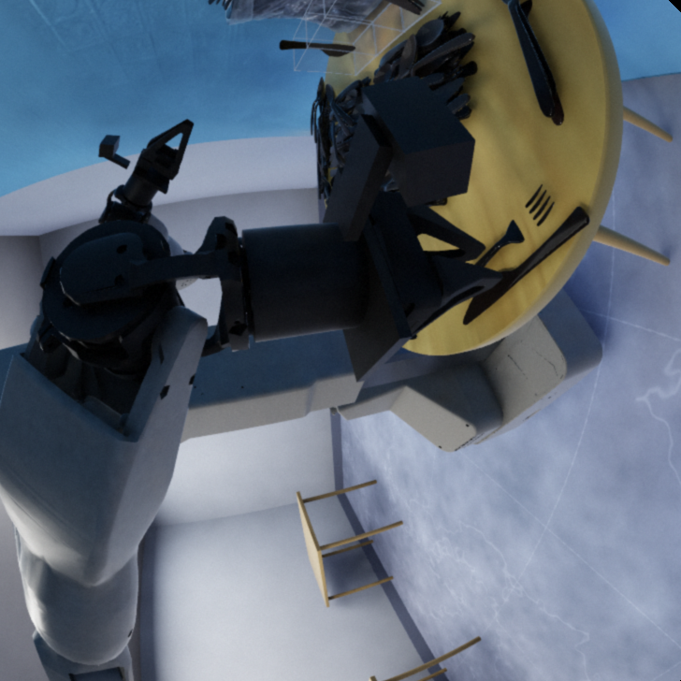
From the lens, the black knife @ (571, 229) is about 17.1 cm away.
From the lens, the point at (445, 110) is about 8.3 cm away.
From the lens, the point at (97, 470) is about 10.7 cm away.
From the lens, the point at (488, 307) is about 26.7 cm away.
